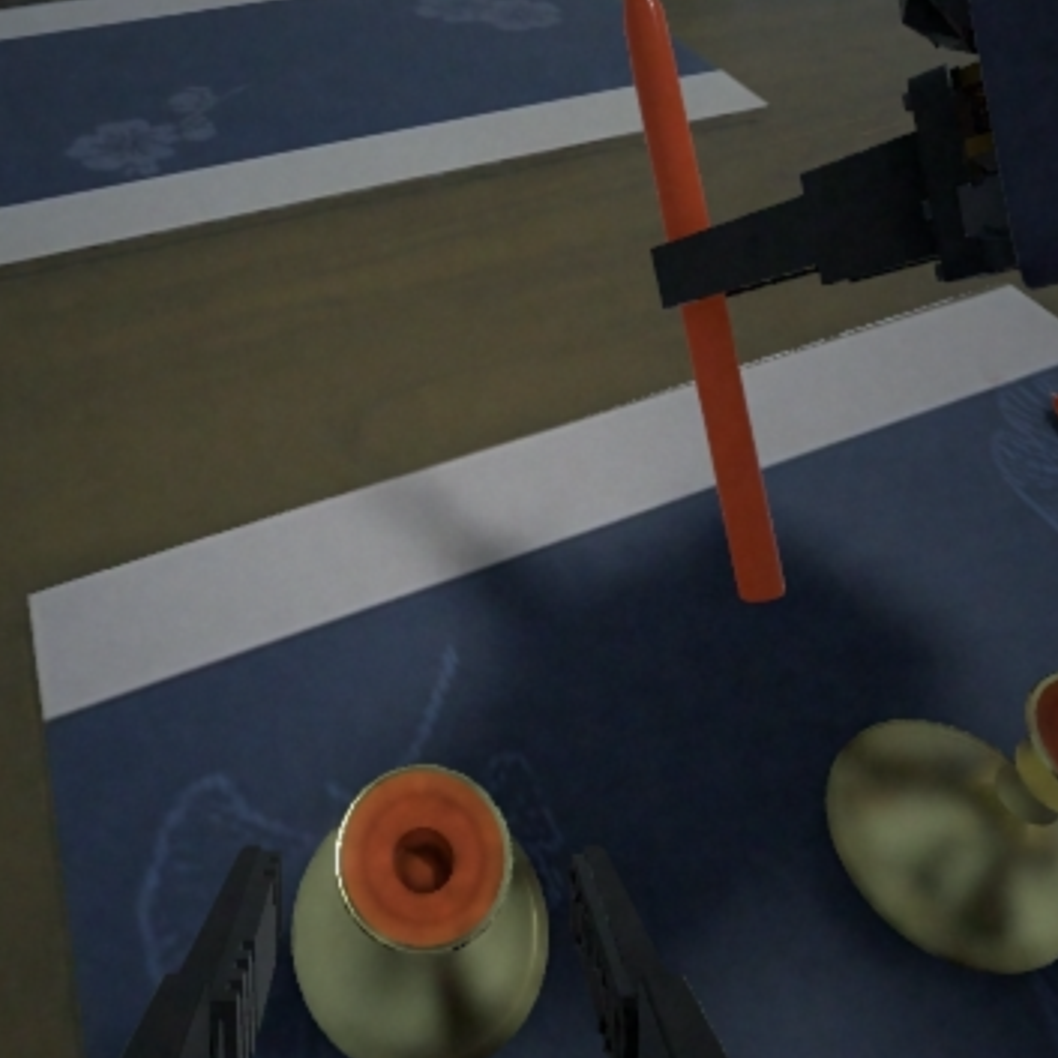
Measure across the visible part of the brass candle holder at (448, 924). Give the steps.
Physical size ~ 6.6 cm
Opposite edges: (299, 986), (533, 869)
Size in pixels = sqrt((533 - 299)**2 + (986 - 869)**2) = 262 px
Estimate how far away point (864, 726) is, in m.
0.25
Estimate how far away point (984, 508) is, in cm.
30.2
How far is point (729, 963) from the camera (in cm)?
20.9
